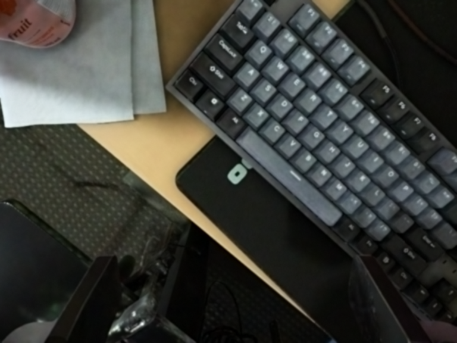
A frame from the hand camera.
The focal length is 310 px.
Input: find the forward offset of the black cable @ column 370, row 13 from the fingertips along the approach axis
(a) 20 centimetres (b) 9 centimetres
Output: (a) 20 centimetres
Input: The black cable @ column 370, row 13 sits on which side of the fingers, left or right?
(a) left (b) right
Output: (b) right
Input: Is the separation between the red cable @ column 408, row 22 and the tool tip below 58 centimetres?
(a) Yes (b) No
Output: (a) Yes
Input: Between the surface at column 31, row 17 and the surface at column 359, row 147, which sits closer to the tool tip?
(a) the surface at column 359, row 147 (b) the surface at column 31, row 17
Output: (a) the surface at column 359, row 147
Input: Which way is the surface at column 84, row 36, left or right of the gripper jaws?
(a) left (b) right
Output: (a) left
